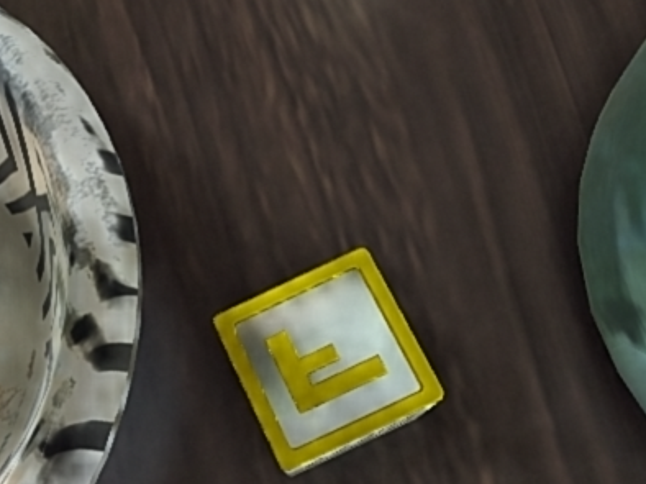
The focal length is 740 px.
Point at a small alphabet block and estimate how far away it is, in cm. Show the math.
Pixel: (281, 343)
Edge pixels: (291, 280), (367, 440)
Size in the image = √((367 - 291)² + (440 - 280)²) = 177 px
Physical size ≈ 3.0 cm
Depth = focal length · physical size / size in the image = 740 · 3.0 / 177 = 12.5 cm
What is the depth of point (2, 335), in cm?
16.2
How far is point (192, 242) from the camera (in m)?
0.166
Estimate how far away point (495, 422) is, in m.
0.149
